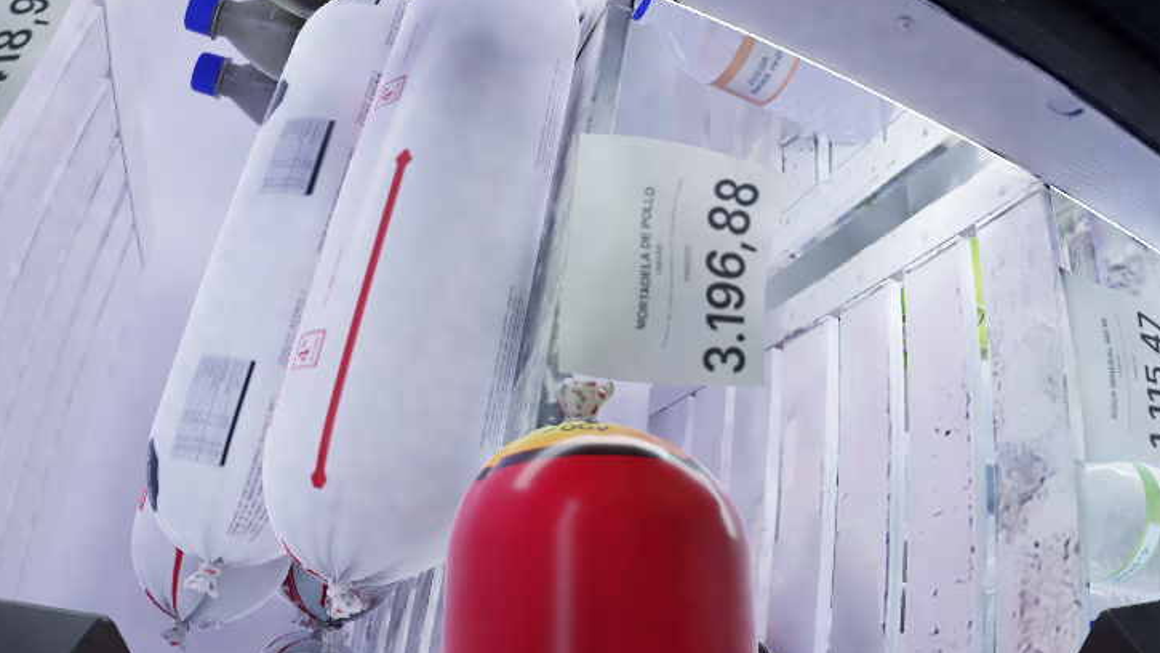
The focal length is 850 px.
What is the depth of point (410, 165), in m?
0.279
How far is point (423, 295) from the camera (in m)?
0.260
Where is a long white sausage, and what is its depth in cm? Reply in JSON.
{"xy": [357, 383], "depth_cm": 24.5}
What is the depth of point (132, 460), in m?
0.641
